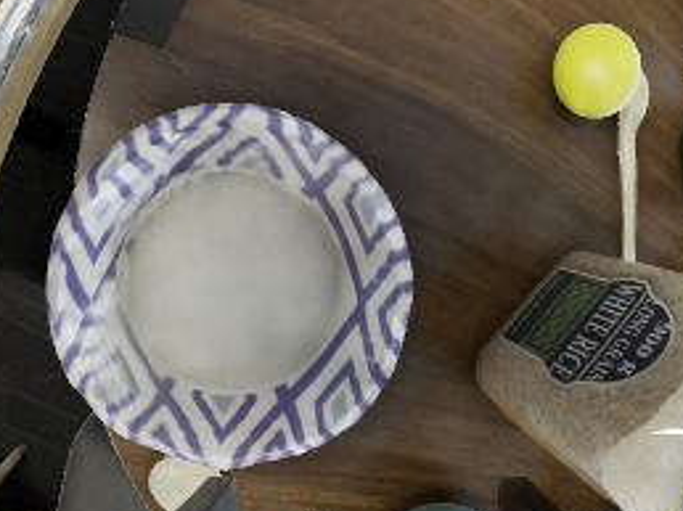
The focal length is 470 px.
Distance from the claw tips to the patterned dish seen at [194, 350] is estimated at 126 mm.
Distance from the claw tips to the lemon seen at [581, 67] is estimated at 213 mm.
Distance from the claw tips to the surface at [255, 46] is estimated at 191 mm.
Distance from the claw tips to the surface at [448, 25] is estimated at 218 mm.
